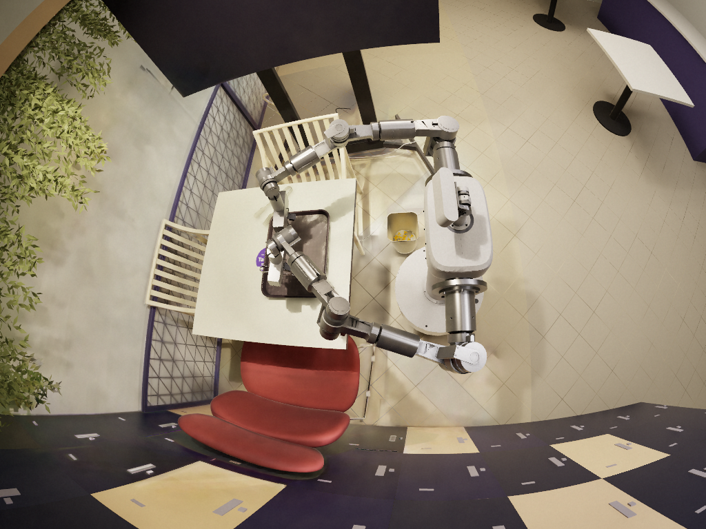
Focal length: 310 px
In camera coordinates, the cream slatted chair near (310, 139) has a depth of 6 feet.
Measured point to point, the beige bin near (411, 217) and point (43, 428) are 7 feet apart.
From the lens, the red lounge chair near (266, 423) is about 4 feet away.
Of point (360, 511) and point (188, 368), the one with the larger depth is point (188, 368).
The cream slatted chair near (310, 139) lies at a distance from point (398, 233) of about 3 feet.
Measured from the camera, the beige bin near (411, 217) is 6 feet away.
